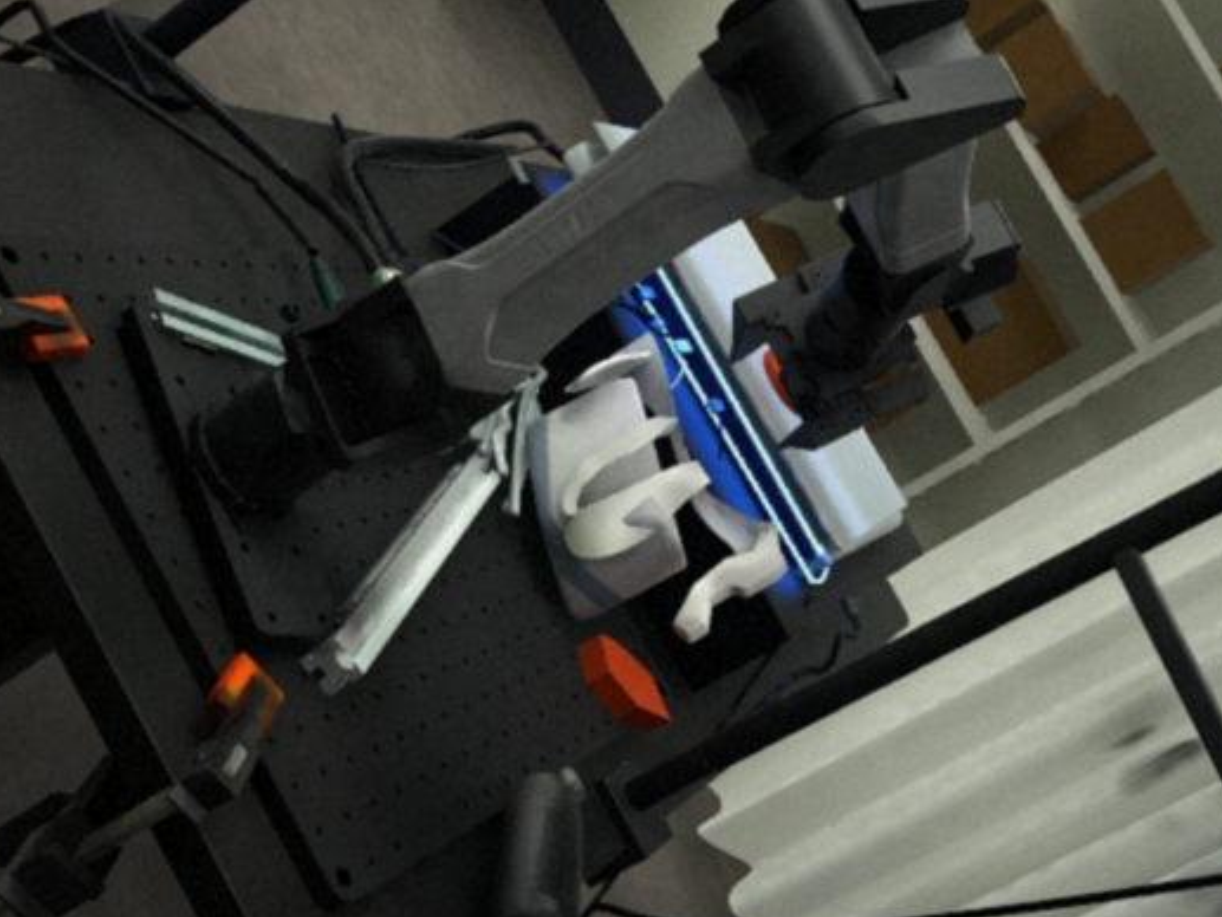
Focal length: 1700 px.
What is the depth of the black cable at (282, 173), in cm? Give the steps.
Real span ≈ 23.5 cm
Opposite edges: (113, 14), (382, 266)
Span in pixels = √((382 − 113)² + (266 − 14)²) = 369 px
Distance = focal length × real span ÷ span in pixels = 1700 × 23.5 ÷ 369 = 108.3 cm
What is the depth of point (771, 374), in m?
1.42
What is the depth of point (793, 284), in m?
1.22
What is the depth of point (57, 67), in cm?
107.6
